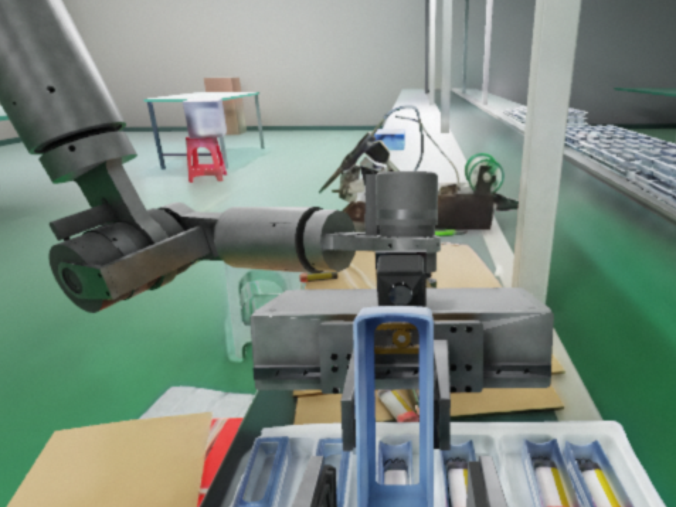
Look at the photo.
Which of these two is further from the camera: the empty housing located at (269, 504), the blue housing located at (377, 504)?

The empty housing

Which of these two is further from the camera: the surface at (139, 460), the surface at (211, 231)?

The surface at (139, 460)

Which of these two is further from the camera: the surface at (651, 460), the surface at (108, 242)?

The surface at (108, 242)

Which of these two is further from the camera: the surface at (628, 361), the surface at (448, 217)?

The surface at (448, 217)

